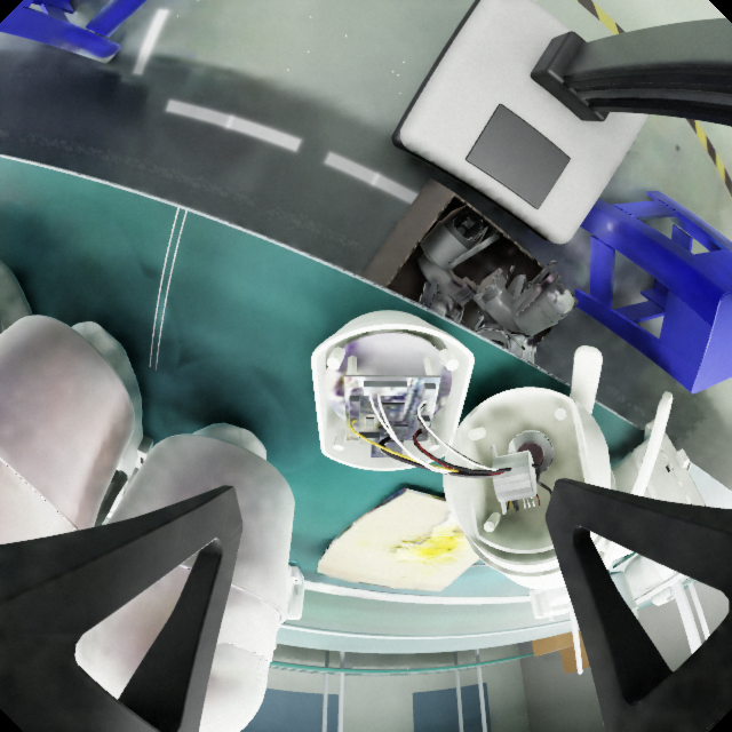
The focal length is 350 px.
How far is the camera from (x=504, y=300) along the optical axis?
71.2 cm

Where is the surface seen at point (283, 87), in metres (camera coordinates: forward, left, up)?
(0.632, 0.202, 0.677)

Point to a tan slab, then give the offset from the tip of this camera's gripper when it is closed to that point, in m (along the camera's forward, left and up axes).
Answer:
(406, 522), offset (0.199, -0.027, -0.100)

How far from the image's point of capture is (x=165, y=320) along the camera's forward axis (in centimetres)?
16.6

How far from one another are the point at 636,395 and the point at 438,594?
4.557 feet

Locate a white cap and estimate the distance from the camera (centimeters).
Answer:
[384, 364], 15.6 centimeters

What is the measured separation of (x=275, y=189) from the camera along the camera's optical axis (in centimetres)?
79.7

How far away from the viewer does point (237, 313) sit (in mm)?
164

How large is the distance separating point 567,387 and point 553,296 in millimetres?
512

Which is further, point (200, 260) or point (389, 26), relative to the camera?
point (389, 26)

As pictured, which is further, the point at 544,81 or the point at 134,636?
the point at 544,81

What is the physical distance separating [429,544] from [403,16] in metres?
1.028

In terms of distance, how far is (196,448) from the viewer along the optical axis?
14.6 cm

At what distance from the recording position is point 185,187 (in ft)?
2.533

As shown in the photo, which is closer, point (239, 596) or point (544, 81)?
point (239, 596)

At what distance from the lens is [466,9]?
491 millimetres

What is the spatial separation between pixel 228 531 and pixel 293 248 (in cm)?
11.7

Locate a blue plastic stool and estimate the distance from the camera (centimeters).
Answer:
(705, 320), 44.7 centimeters

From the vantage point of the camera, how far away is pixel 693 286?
45.6cm

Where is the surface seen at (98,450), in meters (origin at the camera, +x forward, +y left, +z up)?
(0.110, 0.110, -0.035)
